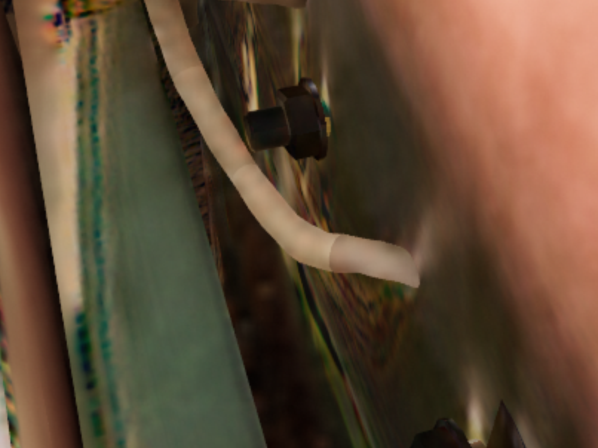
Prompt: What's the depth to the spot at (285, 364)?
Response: approx. 40.2cm

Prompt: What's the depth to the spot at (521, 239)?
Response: approx. 12.8cm

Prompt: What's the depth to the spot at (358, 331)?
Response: approx. 24.1cm

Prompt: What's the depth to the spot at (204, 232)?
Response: approx. 21.0cm

